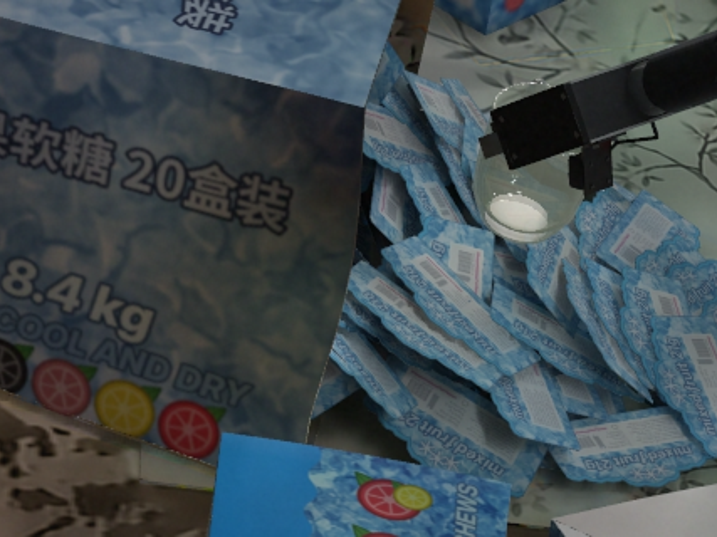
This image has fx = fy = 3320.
Question: Point column 76, row 462 to point column 348, row 26, how far?
[A] 0.40m
[B] 0.71m
[C] 1.27m
Answer: A

Question: How far away does point column 209, row 114 sit from the point where this was shot?
[A] 1.64m
[B] 2.46m
Answer: B

Question: How far away does point column 76, row 462 sit from the point where this was shot?
[A] 1.05m
[B] 1.64m
[C] 2.56m
[D] 3.99m
Answer: C

Question: At what distance from the camera does point column 31, row 514 appear?
[A] 2.50m
[B] 4.49m
Answer: A

Question: More than 6m between the camera and point column 348, row 26?
[A] No
[B] Yes
Answer: A

Question: How far back from the lens is point column 652, row 400?
[A] 2.68m
[B] 1.26m
Answer: A

Question: Point column 385, row 521 is how far from the camera?
[A] 2.26m
[B] 1.03m
Answer: A

